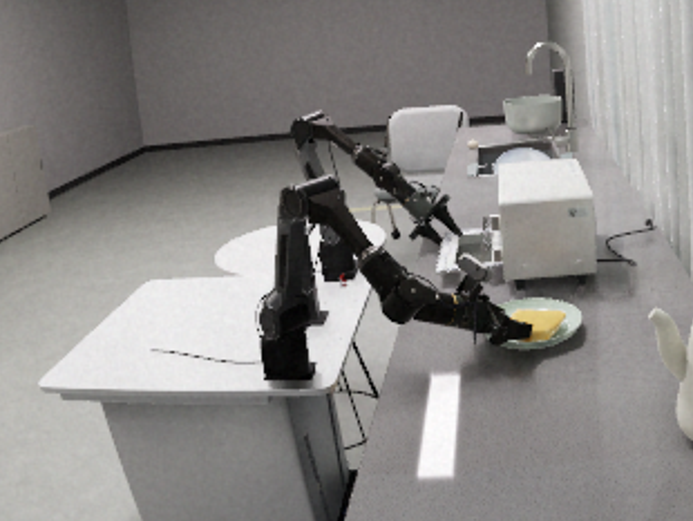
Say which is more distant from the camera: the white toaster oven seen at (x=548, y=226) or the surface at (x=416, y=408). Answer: white toaster oven seen at (x=548, y=226)
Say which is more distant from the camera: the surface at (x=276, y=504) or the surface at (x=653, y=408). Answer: surface at (x=276, y=504)
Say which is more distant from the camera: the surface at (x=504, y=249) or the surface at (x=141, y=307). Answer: surface at (x=141, y=307)
